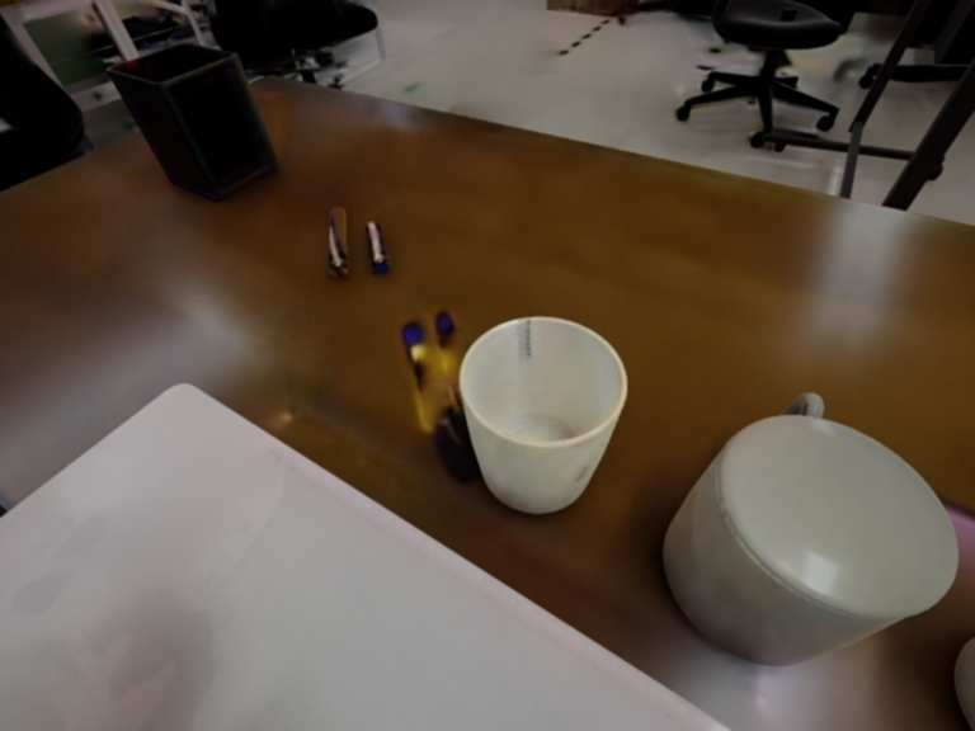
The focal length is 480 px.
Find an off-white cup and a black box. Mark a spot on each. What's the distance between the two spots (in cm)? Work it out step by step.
Off-white cup: at (569, 395), depth ≈ 29.0 cm
Black box: at (231, 155), depth ≈ 51.8 cm
Difference across the image ≈ 40.9 cm
Depth difference = 51.8 − 29.0 = 22.8 cm
Total distance = √(difference across the image² + depth difference²) = √(40.9² + 22.8²) = 46.8 cm
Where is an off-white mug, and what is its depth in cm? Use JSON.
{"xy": [776, 622], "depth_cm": 18.7}
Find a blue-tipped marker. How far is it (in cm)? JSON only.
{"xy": [380, 250], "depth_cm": 43.1}
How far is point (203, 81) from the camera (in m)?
0.47
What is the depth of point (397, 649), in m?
0.21
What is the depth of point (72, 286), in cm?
44.0
